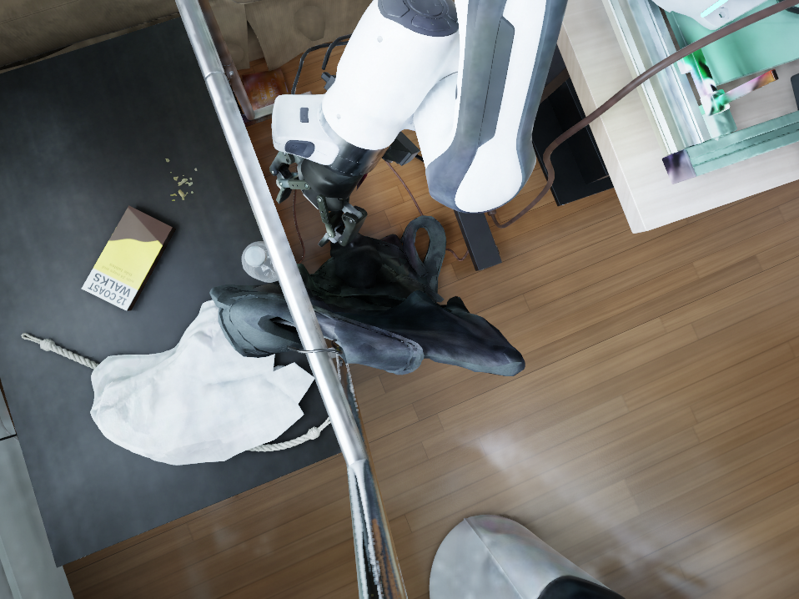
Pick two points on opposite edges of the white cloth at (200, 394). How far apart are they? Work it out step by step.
Real span: about 22.1 cm
Edges: (174, 347), (235, 455)
Apparent span = sqrt((235 - 174)^2 + (455 - 347)^2) = 124 px
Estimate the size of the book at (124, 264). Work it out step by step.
Real span: about 17.2 cm
Edges: (105, 300), (151, 216)
Apparent span = sqrt((151 - 105)^2 + (300 - 216)^2) = 96 px
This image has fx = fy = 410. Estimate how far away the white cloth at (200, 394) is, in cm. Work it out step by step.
Distance = focal length * real span / apparent span = 410 * 22.1 / 124 = 73.1 cm
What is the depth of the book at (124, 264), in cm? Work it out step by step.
Distance = focal length * real span / apparent span = 410 * 17.2 / 96 = 73.5 cm
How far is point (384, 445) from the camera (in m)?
1.211
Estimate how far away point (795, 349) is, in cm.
129.3
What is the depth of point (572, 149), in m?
1.156
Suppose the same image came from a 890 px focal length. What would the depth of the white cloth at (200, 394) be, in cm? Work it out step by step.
Distance = focal length * real span / apparent span = 890 * 22.1 / 124 = 158.6 cm
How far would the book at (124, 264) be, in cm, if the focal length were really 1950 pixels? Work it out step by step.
Distance = focal length * real span / apparent span = 1950 * 17.2 / 96 = 349.4 cm
